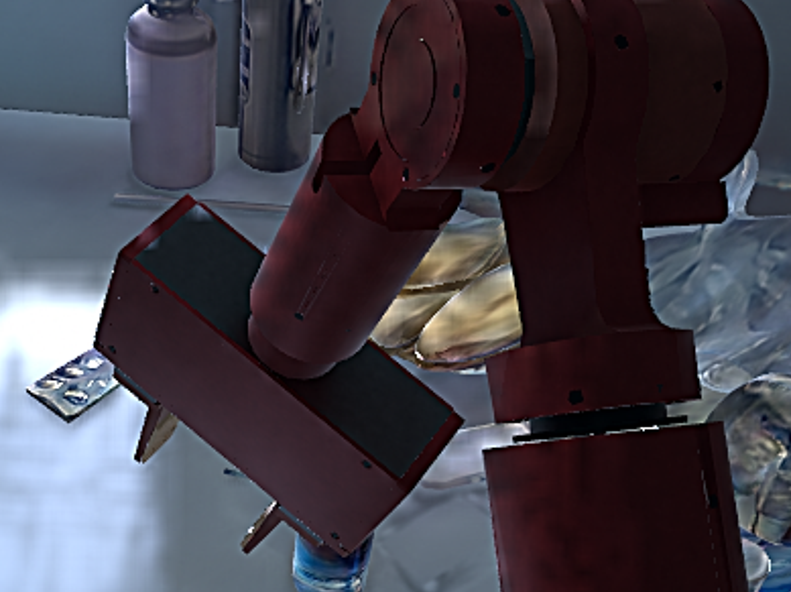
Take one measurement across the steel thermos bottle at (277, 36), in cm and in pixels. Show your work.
True size: about 6.6 cm
Edges: (242, 34), (318, 40)
Size in the image = sqrt((318 - 242)^2 + (40 - 34)^2) = 76 px
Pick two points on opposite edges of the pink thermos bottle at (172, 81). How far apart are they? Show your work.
True size: about 7.4 cm
Edges: (128, 81), (215, 81)
Size in the image = 215 - 128 = 87 px
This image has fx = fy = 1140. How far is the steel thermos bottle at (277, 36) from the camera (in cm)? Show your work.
Distance from the camera = focal length * true size / size in the image = 1140 * 6.6 / 76 = 99.0 cm
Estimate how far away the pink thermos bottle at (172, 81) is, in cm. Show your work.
Distance from the camera = focal length * true size / size in the image = 1140 * 7.4 / 87 = 97.0 cm
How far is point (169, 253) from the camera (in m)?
0.435
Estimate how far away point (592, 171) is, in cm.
30.5
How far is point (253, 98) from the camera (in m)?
1.016
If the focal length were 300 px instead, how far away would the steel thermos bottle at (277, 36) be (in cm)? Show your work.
Distance from the camera = focal length * true size / size in the image = 300 * 6.6 / 76 = 26.1 cm
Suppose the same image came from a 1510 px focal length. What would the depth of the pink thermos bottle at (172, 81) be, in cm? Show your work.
Distance from the camera = focal length * true size / size in the image = 1510 * 7.4 / 87 = 128.4 cm
